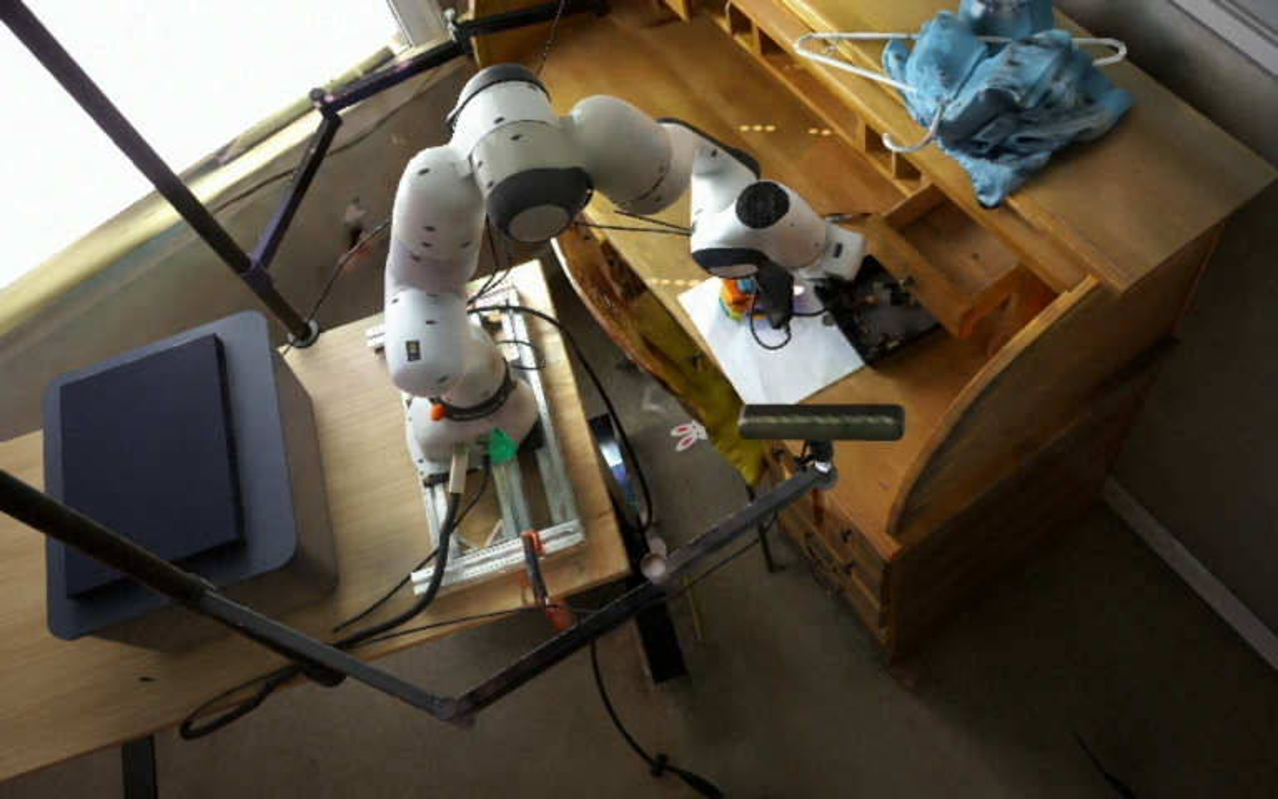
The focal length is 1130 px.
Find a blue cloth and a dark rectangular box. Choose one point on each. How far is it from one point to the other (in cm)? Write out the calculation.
Blue cloth: at (992, 119), depth ≈ 138.3 cm
Dark rectangular box: at (142, 481), depth ≈ 164.8 cm
Difference across the image ≈ 124.9 cm
Depth difference = 164.8 - 138.3 = 26.5 cm
Total distance = √(difference across the image² + depth difference²) = √(124.9² + 26.5²) = 127.7 cm
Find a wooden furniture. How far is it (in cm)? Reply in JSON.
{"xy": [604, 303], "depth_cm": 204.1}
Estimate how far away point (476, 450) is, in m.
1.791
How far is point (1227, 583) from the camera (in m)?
2.168
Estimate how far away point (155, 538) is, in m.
1.602
